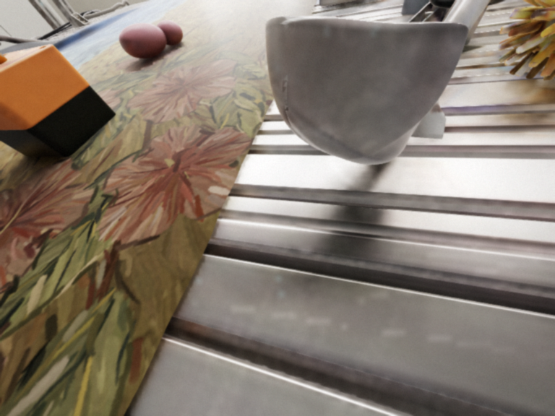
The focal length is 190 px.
Of the spot at pixel column 100, row 202 and the orange-topped button box near column 40, row 94, is the latter farther from the camera? Answer in JSON.
Answer: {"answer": true}
Now find how far the spot at pixel column 100, row 202 is from the orange-topped button box near column 40, row 94. Use cm. Answer in JSON.
Answer: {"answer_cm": 12}
What distance separates the spot at pixel column 405, row 158 from the camera in cm? Answer in JSON.
Answer: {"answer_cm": 12}
Depth check: which is nearer the camera, the spot at pixel column 501, row 383 or the spot at pixel column 16, row 359? Answer in JSON.
Answer: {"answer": "spot at pixel column 501, row 383"}
Estimate depth: the spot at pixel column 107, row 240. Use cm. Answer in JSON.
Answer: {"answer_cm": 12}
How far do you reckon the spot at pixel column 99, row 193 is from the spot at pixel column 107, row 240 in cm? Answer in JSON.
Answer: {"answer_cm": 5}
Estimate depth: the spot at pixel column 416, row 396. Use cm. Answer in JSON.
Answer: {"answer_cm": 7}
